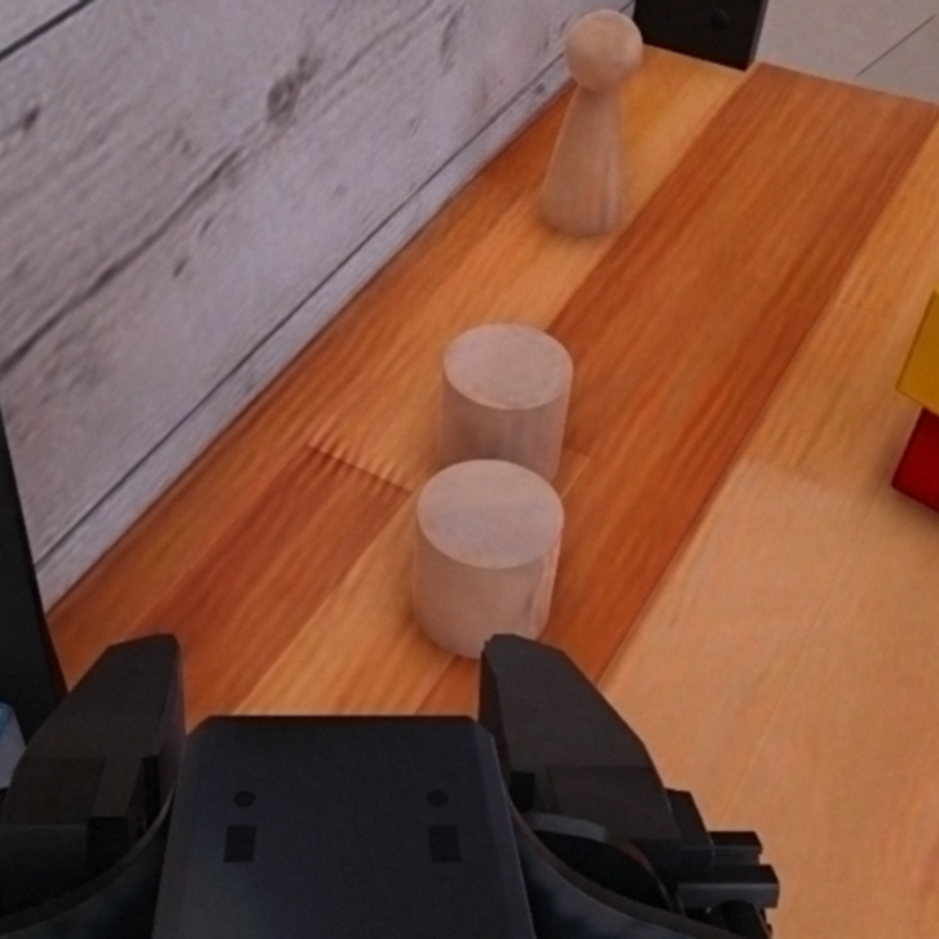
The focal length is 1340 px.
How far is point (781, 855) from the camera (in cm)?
24.6
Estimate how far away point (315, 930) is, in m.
0.099
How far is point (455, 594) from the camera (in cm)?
26.5
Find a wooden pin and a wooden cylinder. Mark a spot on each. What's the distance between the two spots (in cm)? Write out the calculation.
Wooden pin: pixel (603, 54), depth ≈ 34.1 cm
Wooden cylinder: pixel (501, 540), depth ≈ 26.1 cm
Gap across the image ≈ 12.5 cm
Depth gap = 34.1 - 26.1 = 8.0 cm
Straight-line distance = √(gap across the image² + depth gap²) = √(12.5² + 8.0²) = 14.8 cm
